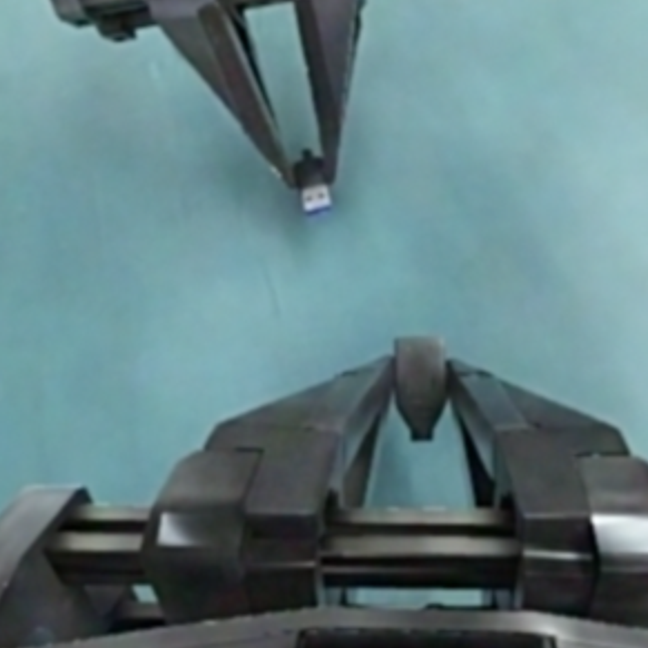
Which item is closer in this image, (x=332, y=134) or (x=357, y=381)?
(x=357, y=381)

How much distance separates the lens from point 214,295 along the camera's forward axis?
0.253 metres

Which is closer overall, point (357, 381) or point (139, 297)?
point (357, 381)

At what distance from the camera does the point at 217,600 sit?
0.082m

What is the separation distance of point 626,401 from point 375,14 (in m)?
0.289

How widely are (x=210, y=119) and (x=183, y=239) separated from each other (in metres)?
0.087

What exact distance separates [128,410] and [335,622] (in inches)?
7.91

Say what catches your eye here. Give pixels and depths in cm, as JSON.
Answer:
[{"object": "dark grey usb connector", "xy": [417, 399], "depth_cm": 15.2}]

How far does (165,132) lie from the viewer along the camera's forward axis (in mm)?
316

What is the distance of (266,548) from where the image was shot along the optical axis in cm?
8.0

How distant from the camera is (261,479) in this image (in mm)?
85

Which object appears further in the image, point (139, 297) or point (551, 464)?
point (139, 297)

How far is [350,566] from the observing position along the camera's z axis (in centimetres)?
8.1

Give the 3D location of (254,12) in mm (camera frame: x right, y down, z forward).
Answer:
(-36, -209, 350)

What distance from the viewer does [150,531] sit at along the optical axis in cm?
8.1

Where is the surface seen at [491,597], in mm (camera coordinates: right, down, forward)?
(40, 62, 99)

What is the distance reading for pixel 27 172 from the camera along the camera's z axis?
0.329m

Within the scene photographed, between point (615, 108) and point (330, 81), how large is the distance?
16.0cm
